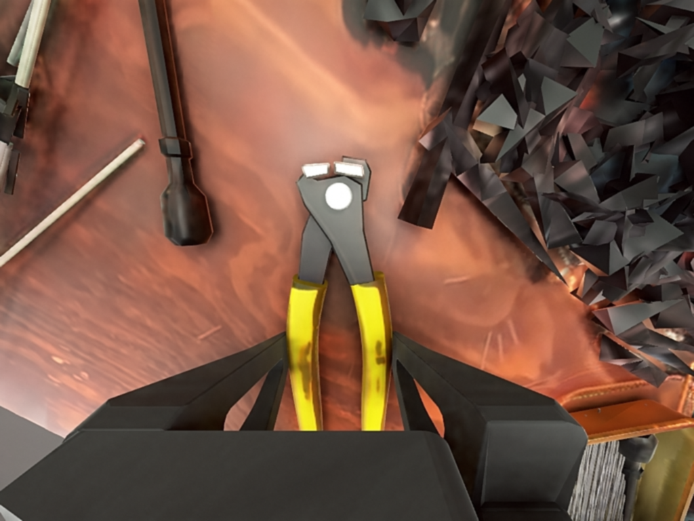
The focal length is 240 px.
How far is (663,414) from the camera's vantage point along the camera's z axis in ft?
0.40

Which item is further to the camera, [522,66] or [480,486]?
[522,66]

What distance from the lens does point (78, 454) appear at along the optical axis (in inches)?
1.56

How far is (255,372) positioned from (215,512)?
0.155 ft

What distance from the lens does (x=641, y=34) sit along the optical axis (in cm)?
7.4

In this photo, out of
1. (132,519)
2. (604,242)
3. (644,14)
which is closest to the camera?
(132,519)

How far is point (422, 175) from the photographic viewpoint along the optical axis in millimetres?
92

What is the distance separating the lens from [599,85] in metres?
0.08

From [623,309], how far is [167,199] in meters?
0.20

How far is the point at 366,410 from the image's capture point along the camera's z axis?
126 mm

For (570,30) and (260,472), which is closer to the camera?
(260,472)

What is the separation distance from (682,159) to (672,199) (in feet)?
0.05

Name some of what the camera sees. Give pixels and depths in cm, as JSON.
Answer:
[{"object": "yellow handled pliers", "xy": [333, 220], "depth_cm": 9.5}]

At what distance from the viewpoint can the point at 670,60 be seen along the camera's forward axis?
0.07 m

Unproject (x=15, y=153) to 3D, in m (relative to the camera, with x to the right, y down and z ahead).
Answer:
(-0.121, -0.039, 0.087)

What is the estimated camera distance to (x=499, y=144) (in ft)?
0.26

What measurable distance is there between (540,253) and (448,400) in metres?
0.08

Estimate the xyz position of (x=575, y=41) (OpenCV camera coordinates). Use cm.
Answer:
(6.8, -6.5, 7.1)
